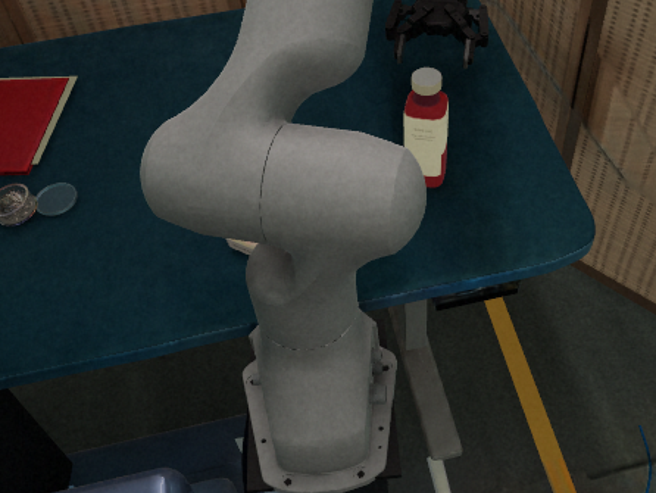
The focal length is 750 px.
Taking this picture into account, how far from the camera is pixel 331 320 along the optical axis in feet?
2.502

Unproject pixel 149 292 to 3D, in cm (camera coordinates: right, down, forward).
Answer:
(-23.8, 6.0, 103.4)

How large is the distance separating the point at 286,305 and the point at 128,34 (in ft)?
2.878

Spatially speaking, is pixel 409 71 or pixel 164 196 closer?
pixel 164 196

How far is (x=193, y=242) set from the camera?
108.2 cm

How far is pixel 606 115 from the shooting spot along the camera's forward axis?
1452 millimetres

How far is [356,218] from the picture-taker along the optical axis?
611 mm

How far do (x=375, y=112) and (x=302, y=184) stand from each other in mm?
634

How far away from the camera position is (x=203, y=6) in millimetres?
1672

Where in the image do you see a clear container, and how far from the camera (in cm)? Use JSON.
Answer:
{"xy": [15, 217], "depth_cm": 111.6}

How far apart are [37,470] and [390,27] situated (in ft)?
2.672

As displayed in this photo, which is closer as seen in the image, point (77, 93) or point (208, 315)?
point (208, 315)

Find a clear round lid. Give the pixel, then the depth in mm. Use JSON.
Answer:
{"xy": [59, 197], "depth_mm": 1157}

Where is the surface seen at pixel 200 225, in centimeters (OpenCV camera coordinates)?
(-11.0, -1.8, 66.2)

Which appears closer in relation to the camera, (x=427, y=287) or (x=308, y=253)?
(x=308, y=253)

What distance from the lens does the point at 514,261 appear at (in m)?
1.008

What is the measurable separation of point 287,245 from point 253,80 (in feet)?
0.464

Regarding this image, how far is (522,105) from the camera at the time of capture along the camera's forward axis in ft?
3.931

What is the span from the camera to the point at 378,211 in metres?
0.607
